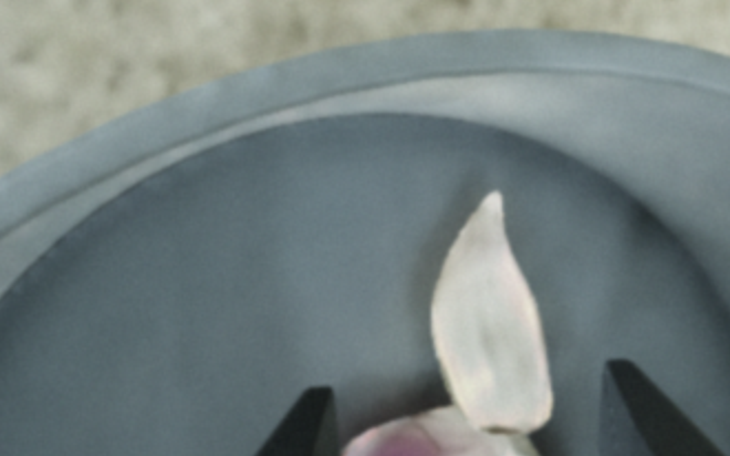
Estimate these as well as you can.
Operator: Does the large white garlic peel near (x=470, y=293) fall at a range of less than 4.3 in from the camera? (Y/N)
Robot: N.
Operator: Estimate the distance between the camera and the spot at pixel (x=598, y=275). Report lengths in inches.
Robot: 7
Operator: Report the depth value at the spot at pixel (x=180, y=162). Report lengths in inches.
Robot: 6
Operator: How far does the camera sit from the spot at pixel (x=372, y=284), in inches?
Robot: 7
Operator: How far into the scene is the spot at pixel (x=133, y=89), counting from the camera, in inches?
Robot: 6
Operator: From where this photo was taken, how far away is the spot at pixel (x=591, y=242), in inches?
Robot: 7
